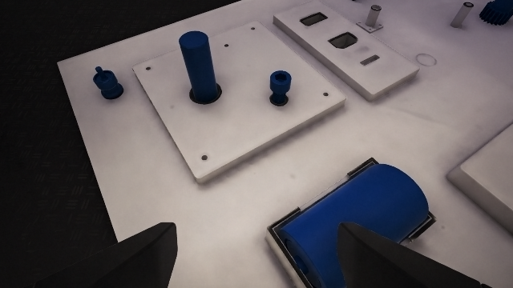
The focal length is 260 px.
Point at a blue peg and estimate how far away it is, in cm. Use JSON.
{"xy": [192, 54], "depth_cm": 14.1}
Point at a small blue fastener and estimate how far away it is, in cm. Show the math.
Position in the image: (276, 87)
Endpoints: (280, 70), (280, 103)
Size in the image = 103 - 70 = 33 px
Actual size ~ 2.1 cm
Depth = focal length * actual size / size in the image = 260 * 2.1 / 33 = 16.5 cm
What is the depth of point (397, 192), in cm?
10.9
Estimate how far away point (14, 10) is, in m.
0.261
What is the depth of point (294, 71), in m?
0.186
